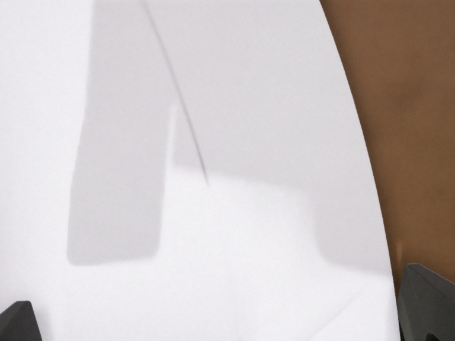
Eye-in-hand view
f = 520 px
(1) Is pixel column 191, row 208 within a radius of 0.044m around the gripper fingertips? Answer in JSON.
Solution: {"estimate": true}
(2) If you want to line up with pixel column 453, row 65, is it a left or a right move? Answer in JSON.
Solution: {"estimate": "right"}
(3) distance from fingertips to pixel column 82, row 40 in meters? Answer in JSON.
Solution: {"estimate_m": 0.070}
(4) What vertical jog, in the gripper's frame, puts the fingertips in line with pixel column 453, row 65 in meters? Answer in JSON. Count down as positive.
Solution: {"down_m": -0.044}
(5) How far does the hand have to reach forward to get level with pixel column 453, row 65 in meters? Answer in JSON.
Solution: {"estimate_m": 0.026}
